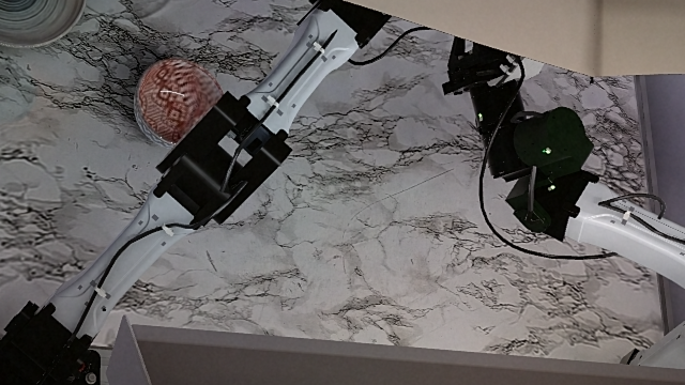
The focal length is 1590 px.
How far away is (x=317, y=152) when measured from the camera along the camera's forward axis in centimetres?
212.4

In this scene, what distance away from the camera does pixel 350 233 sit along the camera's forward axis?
2104 mm

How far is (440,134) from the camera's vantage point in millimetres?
2223

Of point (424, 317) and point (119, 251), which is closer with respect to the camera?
point (119, 251)

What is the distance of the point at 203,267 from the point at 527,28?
695 mm

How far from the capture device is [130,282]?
168.8 cm

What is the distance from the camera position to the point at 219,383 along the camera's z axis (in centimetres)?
113.6

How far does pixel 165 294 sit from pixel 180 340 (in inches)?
33.77

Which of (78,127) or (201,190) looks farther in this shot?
(78,127)

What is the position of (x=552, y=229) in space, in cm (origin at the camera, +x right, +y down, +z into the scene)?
(24.4, 4.3, 184.7)

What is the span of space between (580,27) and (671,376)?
13.07 inches

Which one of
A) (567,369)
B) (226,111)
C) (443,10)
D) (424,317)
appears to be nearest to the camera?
(567,369)

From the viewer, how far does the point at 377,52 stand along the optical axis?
2.22 m

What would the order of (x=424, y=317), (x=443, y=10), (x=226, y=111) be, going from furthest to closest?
1. (x=424, y=317)
2. (x=226, y=111)
3. (x=443, y=10)

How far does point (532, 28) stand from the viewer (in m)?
1.44

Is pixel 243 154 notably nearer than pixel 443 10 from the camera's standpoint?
No

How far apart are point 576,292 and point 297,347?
45.07 inches

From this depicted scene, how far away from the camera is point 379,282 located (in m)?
2.10

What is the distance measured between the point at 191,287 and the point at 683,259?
60.5cm

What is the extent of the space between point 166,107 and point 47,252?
10.11 inches

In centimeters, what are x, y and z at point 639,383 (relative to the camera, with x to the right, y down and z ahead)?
(23.8, 15.3, 127.2)

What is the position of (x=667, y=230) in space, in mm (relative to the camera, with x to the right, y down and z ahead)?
(368, 43, 1801)

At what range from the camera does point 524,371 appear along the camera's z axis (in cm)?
122.5
